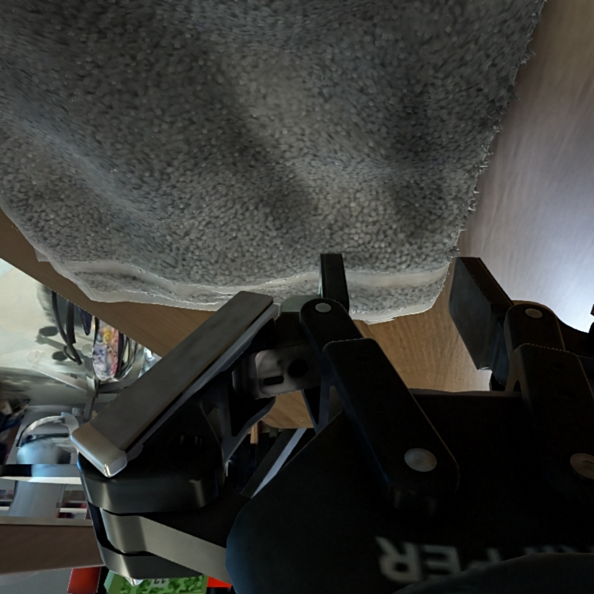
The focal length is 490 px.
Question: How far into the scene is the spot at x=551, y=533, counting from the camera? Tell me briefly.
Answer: 7.1 cm from the camera.

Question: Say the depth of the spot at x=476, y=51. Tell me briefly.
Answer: Somewhere near 10.7 cm.

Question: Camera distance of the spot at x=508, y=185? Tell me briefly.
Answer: Somewhere near 17.5 cm.

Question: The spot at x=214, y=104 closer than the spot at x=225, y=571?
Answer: no

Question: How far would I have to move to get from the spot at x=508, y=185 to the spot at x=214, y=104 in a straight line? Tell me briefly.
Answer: 10.9 cm or so.

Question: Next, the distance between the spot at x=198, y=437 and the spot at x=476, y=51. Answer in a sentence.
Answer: I'd say 9.9 cm.

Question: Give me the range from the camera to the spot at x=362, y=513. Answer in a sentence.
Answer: The depth is 7.4 cm.

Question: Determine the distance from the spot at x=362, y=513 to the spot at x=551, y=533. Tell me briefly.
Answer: About 2.7 cm.

